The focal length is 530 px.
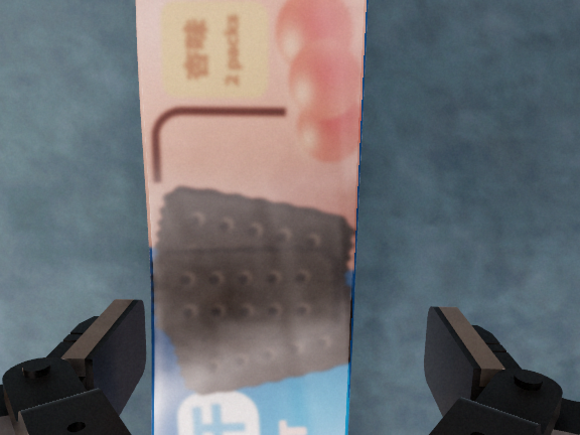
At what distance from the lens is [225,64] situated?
11.5cm

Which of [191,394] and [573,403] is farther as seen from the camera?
[191,394]

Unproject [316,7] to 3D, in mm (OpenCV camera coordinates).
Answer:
(6, -45, 114)

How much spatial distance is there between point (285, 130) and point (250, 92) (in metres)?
0.011

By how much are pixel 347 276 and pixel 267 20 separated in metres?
0.060

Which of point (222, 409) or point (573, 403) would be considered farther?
point (222, 409)

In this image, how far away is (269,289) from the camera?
0.124 metres

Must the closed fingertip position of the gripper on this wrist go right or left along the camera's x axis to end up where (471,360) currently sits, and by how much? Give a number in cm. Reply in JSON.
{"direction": "right", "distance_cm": 4.0}

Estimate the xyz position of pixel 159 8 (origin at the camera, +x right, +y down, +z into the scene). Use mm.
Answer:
(-28, -45, 113)

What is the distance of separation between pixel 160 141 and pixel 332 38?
0.044m

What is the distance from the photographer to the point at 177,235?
0.123 metres

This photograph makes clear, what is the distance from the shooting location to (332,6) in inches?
4.47

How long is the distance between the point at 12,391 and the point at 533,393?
3.73 inches

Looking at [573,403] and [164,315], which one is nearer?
[573,403]

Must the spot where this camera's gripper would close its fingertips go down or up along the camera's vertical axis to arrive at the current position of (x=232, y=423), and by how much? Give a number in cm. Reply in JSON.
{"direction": "down", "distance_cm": 1.9}

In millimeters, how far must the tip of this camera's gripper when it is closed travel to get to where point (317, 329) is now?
27

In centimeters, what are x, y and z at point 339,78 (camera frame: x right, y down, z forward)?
(1.1, -3.1, 11.6)

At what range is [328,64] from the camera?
0.379 ft

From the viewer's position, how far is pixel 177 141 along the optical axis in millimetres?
118

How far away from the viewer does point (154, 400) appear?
0.130 m

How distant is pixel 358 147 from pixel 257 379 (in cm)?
6.0

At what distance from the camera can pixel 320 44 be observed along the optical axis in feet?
0.377

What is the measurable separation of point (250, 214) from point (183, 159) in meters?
0.019

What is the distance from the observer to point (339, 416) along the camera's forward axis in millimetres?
130

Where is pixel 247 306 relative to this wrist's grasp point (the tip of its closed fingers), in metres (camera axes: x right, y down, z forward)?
(-0.009, -0.011, -0.026)
